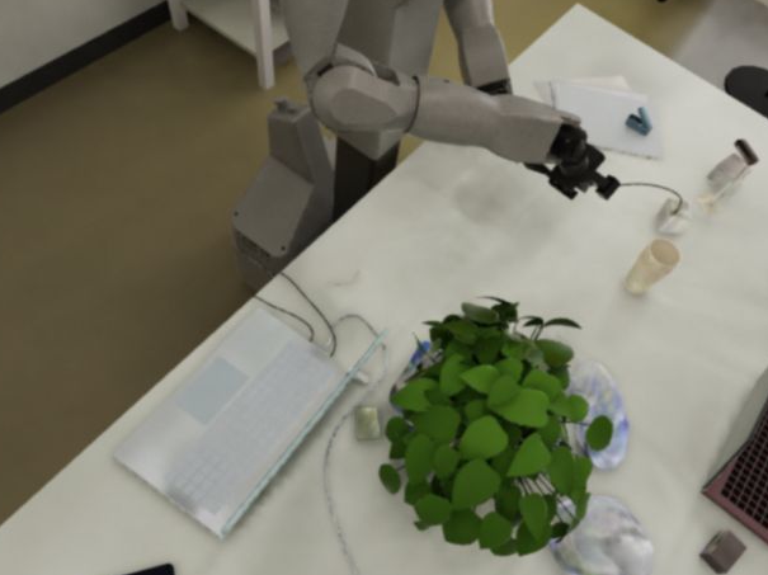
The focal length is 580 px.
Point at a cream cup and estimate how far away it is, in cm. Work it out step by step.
Pixel: (641, 276)
Edges: (628, 289), (673, 243)
Size in the image = √((673 - 628)² + (289 - 243)²) = 64 px
Physical size ≈ 14.2 cm
Distance = focal length × physical size / size in the image = 580 × 14.2 / 64 = 128.7 cm
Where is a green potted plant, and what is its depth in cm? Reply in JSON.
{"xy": [471, 423], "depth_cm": 85.4}
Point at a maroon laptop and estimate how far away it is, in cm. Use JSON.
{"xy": [752, 476], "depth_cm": 118.2}
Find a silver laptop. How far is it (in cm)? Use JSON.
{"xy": [254, 427], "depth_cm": 104.0}
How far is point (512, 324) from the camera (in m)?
1.26
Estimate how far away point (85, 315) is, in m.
1.86
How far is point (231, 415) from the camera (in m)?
1.04
